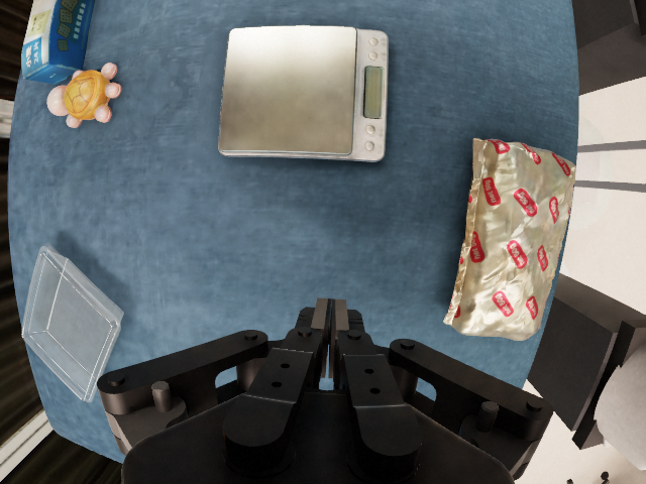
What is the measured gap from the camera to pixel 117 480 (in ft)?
1.948

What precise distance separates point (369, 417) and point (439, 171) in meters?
0.215

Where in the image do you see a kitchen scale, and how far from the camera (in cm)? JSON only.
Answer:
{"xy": [324, 92], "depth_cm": 21.5}

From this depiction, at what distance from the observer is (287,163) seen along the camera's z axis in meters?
0.243

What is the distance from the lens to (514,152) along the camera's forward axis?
0.658 feet

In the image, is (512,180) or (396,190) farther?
(396,190)

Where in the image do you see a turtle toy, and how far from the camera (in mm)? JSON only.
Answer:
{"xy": [81, 98], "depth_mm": 211}

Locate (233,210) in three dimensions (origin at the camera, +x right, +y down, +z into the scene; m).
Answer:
(-0.070, -0.025, 0.251)

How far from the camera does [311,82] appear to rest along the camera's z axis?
214mm

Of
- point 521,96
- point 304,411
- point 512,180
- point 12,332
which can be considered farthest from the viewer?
point 12,332

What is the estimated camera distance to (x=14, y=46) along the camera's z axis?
0.937 feet

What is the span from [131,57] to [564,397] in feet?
2.027

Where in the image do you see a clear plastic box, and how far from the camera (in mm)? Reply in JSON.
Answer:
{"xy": [72, 327], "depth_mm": 245}

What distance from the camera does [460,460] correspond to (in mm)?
55

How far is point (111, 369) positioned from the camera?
288 mm

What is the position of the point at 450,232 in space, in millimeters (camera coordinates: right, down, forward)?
(100, -8, 247)

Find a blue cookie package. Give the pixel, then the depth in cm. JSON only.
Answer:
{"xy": [42, 56], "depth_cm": 18.6}

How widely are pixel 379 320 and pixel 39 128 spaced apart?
1.283 ft

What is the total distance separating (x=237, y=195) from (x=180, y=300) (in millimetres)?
107

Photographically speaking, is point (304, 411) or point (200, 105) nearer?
point (304, 411)

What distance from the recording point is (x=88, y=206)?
0.840 feet
